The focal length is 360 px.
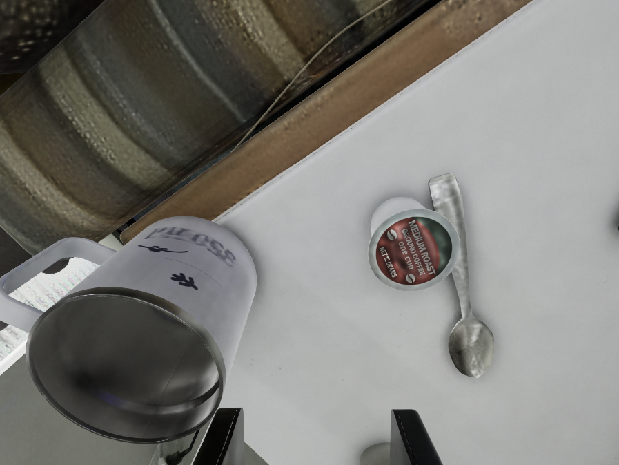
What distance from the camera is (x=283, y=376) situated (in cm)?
29.2

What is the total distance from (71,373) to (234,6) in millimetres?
235

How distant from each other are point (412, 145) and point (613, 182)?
128 mm

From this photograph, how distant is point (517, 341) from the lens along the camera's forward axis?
0.270 metres

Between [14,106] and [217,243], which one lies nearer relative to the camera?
[217,243]

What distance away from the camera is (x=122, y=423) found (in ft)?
0.620

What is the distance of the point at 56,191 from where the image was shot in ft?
0.939

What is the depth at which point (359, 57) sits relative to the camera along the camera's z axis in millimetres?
816

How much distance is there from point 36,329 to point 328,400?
0.713 feet

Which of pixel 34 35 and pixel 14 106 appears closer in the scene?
pixel 34 35

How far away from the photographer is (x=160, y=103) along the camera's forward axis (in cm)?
26.1

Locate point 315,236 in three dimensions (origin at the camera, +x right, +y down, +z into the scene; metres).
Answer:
(0.004, 0.003, 0.245)

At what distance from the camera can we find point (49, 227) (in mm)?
298

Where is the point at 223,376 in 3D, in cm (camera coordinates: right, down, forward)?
(-3.9, 6.6, 16.5)

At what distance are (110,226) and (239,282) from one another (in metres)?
0.169

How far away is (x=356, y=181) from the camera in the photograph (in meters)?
0.229

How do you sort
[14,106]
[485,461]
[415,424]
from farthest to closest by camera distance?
1. [485,461]
2. [14,106]
3. [415,424]

